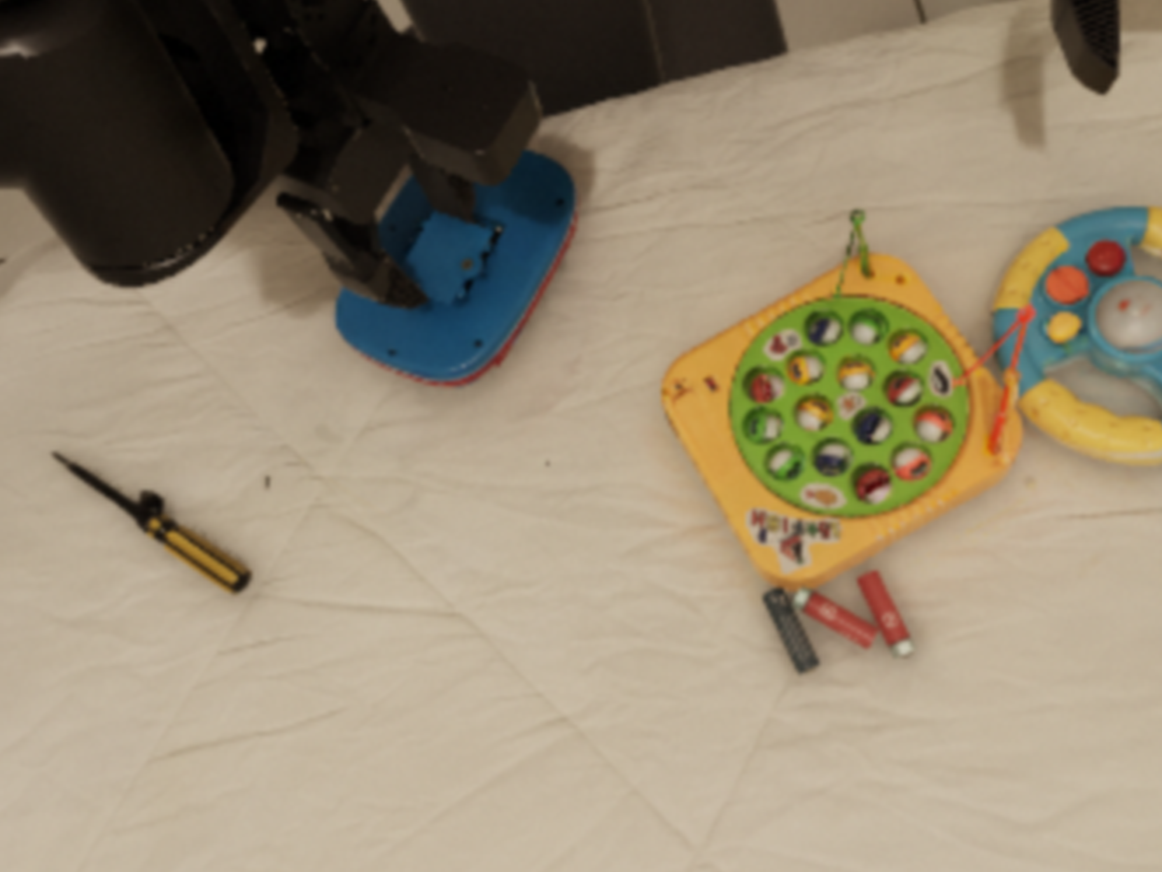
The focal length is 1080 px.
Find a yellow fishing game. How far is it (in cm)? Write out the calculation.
Location: (789, 527)
Endpoints: (711, 493), (968, 344)
Size in pixels = √((968 − 711)² + (493 − 344)²) = 297 px
Actual size ≈ 17.3 cm
Depth = focal length × actual size ÷ size in pixels = 1080 × 17.3 ÷ 297 = 62.9 cm
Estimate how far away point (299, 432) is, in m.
0.707
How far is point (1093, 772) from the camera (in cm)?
57.3
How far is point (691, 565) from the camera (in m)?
0.640
